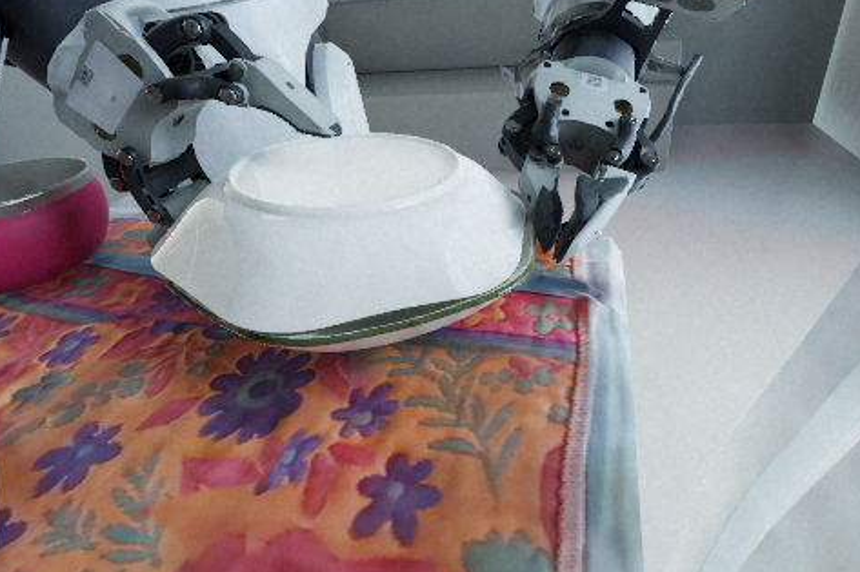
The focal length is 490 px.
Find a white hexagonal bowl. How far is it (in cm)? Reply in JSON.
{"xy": [364, 244], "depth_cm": 20.1}
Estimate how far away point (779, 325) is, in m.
1.386
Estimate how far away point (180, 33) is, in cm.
22.2
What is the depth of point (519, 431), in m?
0.185
